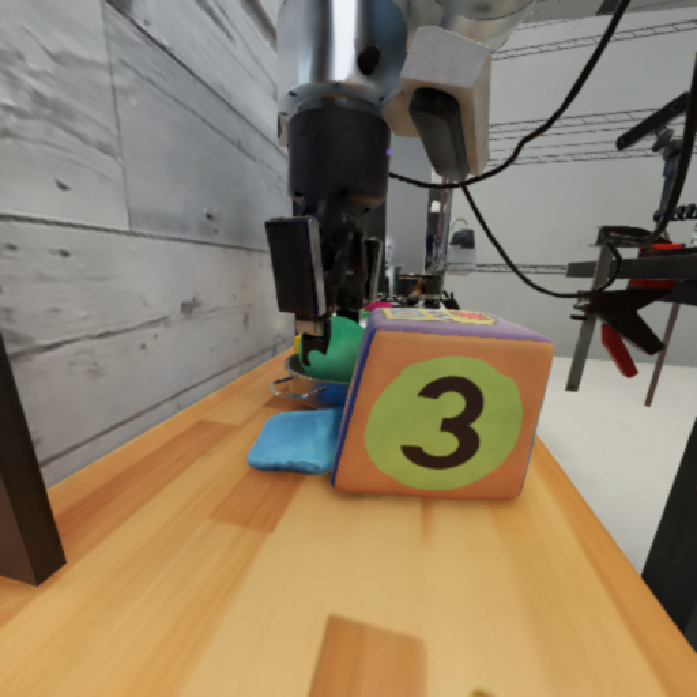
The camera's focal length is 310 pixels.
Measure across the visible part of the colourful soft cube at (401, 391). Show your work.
Physical size ≈ 9.4 cm
Edges: (394, 495), (407, 307)
Size in the image = sqrt((407 - 394)^2 + (495 - 307)^2) = 188 px
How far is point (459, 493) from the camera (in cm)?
14.2
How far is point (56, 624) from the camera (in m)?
0.091
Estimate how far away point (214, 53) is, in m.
0.231
